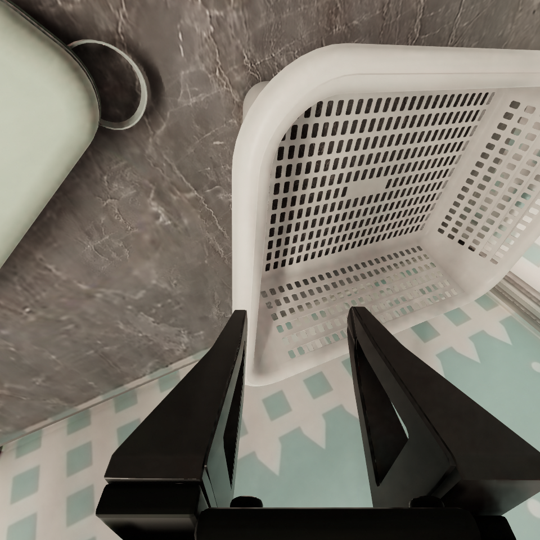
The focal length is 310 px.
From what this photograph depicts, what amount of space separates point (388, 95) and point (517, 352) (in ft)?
1.29

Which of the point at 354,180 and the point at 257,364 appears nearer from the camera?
the point at 257,364

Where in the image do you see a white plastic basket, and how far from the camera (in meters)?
(521,71), 0.156 meters

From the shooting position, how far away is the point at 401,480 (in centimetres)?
8.7

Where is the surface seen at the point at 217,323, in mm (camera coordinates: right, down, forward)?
(-63, 64, 382)

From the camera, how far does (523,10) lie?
0.854 ft

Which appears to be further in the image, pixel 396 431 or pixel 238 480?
pixel 238 480

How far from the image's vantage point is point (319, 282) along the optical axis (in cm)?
36.1

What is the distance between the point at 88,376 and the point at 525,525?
0.47 metres

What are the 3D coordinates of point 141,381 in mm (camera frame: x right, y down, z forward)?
(-161, 139, 397)

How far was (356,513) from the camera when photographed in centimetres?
5.8

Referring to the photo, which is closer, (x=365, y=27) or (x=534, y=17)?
(x=365, y=27)

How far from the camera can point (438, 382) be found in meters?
0.09

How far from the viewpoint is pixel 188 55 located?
0.18 m

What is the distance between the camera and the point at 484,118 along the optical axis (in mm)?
321

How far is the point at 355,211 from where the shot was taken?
1.100ft

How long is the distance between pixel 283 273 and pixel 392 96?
0.649 feet
